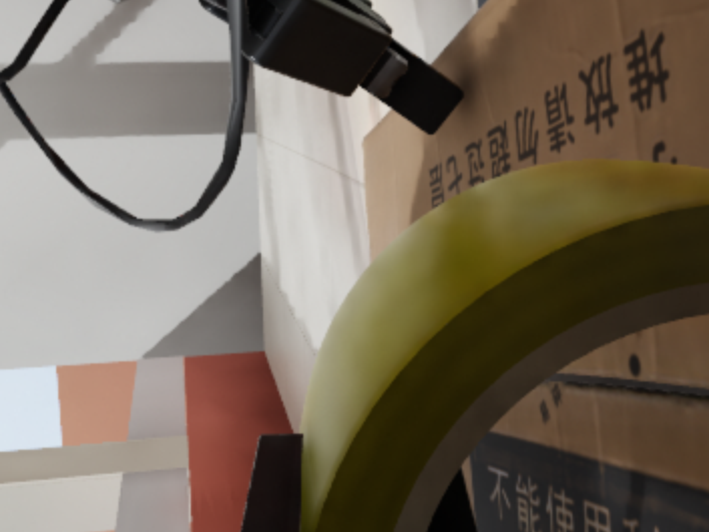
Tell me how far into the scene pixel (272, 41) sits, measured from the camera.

11.3 inches

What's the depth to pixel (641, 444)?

9.9 inches

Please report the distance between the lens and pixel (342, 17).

11.8 inches

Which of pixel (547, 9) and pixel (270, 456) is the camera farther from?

pixel (547, 9)

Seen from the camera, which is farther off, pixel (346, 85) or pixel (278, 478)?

pixel (346, 85)

